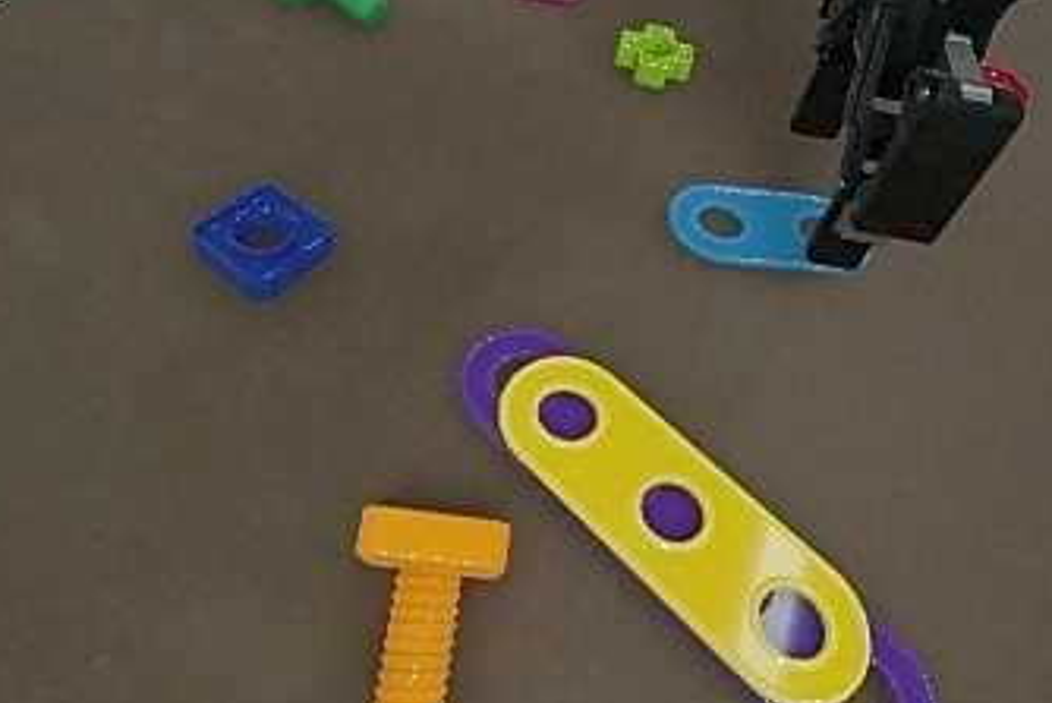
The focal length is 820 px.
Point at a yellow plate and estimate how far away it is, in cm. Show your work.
Location: (612, 468)
Endpoints: (526, 368), (856, 690)
Span in pixels = sqrt((856 - 526)^2 + (690 - 368)^2) = 461 px
True span ≈ 15.5 cm
Depth = focal length * true span / span in pixels = 820 * 15.5 / 461 = 27.6 cm
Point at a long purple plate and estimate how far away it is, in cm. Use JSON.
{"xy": [480, 395], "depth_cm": 31.5}
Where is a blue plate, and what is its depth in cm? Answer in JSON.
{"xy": [770, 247], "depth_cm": 39.4}
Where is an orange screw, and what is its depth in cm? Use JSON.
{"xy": [442, 553], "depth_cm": 23.3}
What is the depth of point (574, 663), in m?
0.260
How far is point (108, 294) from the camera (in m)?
0.325
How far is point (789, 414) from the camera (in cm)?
33.7
